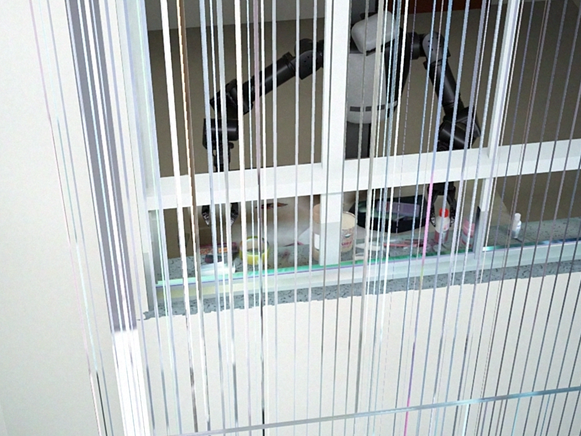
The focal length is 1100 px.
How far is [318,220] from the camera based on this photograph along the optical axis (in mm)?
3610

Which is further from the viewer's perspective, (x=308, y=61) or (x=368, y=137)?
(x=368, y=137)

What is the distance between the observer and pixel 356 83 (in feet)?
13.178

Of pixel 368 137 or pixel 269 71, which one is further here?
pixel 368 137

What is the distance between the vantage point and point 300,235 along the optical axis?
408.4 centimetres

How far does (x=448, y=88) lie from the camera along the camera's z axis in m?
4.067

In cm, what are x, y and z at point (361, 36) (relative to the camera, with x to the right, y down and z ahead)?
(24.8, -63.1, 383.5)

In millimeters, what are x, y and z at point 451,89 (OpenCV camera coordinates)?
(595, -473, 4069)

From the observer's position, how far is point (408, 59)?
4038mm

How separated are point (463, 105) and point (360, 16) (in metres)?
0.515

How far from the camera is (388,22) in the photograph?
3849 mm

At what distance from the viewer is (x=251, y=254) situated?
3.684 meters

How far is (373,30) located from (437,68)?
34.6cm

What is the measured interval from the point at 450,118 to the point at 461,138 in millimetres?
272

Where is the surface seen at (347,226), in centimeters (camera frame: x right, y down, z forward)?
(19.0, 3.0, 369.5)

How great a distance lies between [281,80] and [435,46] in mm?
574

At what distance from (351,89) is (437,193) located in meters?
0.550

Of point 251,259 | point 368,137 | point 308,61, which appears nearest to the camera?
point 251,259

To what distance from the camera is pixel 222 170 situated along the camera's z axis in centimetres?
372.3

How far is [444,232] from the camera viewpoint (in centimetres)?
373.8

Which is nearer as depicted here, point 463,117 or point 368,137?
point 463,117

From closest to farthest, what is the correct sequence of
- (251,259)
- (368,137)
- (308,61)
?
(251,259), (308,61), (368,137)

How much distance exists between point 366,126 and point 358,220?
503 millimetres
